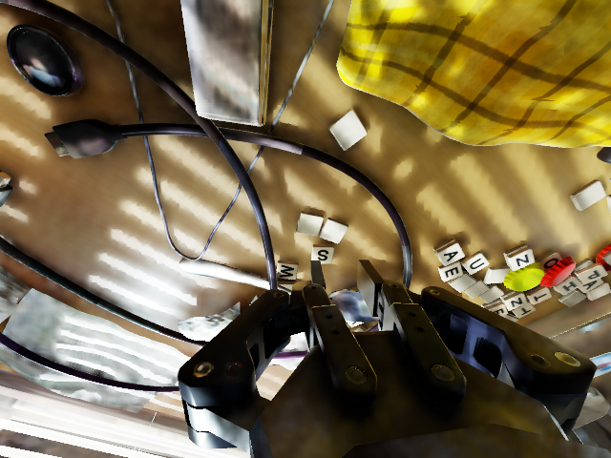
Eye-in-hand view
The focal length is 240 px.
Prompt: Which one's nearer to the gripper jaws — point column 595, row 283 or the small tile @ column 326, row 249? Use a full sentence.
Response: Checking point column 595, row 283 against the small tile @ column 326, row 249, the one nearer my gripper is the small tile @ column 326, row 249.

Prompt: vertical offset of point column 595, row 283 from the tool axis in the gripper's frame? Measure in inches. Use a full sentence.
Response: The up/down move of the end effector in its own frame that lines it up with point column 595, row 283 is 1.5 inches down.

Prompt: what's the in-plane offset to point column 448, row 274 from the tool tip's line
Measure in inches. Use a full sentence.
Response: Aiming the tool tip at point column 448, row 274 without moving forward requires 4.3 inches right and 0.9 inches down.

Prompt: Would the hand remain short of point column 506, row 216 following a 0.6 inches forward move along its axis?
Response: Yes

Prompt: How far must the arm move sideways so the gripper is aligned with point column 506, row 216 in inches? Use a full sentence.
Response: The horizontal offset in the image from the tool tip to point column 506, row 216 is 5.6 inches right.

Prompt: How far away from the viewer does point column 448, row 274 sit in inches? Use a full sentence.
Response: Relative to the camera, point column 448, row 274 sits at a depth of 8.6 inches.

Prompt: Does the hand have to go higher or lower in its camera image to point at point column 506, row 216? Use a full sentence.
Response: For the fingers to point right at point column 506, row 216, the wrist-cam view says move up.

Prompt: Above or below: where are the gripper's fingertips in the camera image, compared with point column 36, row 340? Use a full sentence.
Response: The gripper's fingertips appear above point column 36, row 340 in the camera image.

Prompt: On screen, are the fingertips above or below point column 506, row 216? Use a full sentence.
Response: The fingertips appear below point column 506, row 216 in the picture.

